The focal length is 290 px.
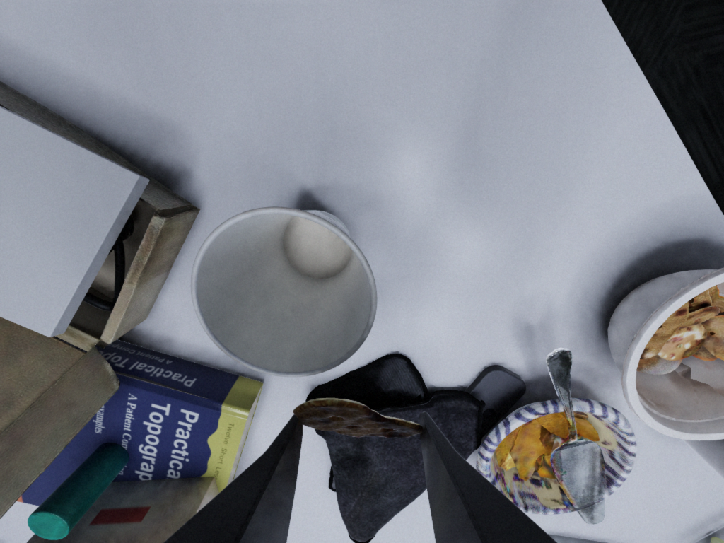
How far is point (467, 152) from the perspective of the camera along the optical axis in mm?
224

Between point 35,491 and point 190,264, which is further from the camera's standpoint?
point 35,491

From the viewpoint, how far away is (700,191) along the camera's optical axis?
0.232 m

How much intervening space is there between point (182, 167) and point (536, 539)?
0.284 m

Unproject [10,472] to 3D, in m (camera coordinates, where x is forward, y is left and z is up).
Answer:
(0.177, 0.215, -0.123)

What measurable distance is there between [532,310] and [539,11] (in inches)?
8.91

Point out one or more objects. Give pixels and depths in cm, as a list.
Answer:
- white bowl (672,401): 25.4 cm
- green cylinder block (85,478): 23.3 cm
- serving spatula (584,471): 28.4 cm

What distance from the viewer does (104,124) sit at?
21.9 cm

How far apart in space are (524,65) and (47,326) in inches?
14.15

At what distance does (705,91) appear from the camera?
0.868 metres

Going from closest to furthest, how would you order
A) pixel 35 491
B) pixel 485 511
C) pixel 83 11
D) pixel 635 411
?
pixel 485 511, pixel 83 11, pixel 635 411, pixel 35 491

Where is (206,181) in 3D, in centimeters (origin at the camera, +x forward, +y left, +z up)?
(23.2, 12.5, 7.2)

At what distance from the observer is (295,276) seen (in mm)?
241

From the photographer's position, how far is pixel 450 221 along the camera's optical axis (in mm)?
241

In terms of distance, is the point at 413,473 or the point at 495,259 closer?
the point at 495,259

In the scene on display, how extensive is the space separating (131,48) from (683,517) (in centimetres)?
73.7

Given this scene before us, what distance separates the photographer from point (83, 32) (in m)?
0.201

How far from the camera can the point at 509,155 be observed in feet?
0.737
